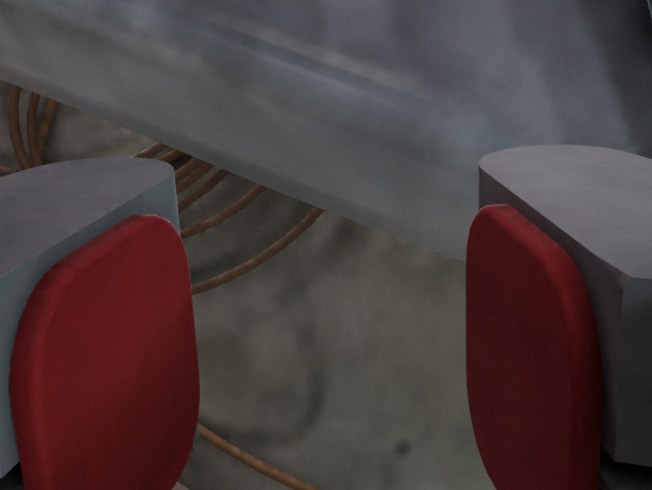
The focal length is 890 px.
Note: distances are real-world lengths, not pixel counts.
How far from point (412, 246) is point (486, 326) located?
2.809 ft

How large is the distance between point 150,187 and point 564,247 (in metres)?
0.045

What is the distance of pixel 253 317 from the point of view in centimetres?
93.8

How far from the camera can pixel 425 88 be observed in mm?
187

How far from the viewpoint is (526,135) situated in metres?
0.183

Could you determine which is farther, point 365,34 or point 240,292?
point 240,292

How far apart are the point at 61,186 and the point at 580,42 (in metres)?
0.128

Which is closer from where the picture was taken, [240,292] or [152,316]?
[152,316]

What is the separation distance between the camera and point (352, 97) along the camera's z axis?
0.625 feet

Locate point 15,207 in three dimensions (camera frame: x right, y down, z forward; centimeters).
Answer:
(-3.1, -0.4, 9.1)

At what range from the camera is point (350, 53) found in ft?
0.625

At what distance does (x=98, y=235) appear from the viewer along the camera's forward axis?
0.086 m

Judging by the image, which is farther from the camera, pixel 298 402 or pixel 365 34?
pixel 298 402

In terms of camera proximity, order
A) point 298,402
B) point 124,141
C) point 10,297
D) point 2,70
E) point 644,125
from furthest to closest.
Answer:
1. point 124,141
2. point 298,402
3. point 2,70
4. point 644,125
5. point 10,297

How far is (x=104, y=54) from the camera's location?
0.720 ft

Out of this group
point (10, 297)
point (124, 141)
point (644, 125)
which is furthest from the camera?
point (124, 141)

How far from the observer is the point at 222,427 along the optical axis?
0.911 metres

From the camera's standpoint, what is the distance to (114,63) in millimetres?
223

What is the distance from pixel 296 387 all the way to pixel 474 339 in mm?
830

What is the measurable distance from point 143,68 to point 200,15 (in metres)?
0.028

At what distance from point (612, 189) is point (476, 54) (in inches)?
4.22

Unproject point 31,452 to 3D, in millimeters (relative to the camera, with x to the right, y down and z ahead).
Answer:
(-24, 17, 75)

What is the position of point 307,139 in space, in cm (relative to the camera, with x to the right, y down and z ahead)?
(-0.4, -2.5, 21.5)
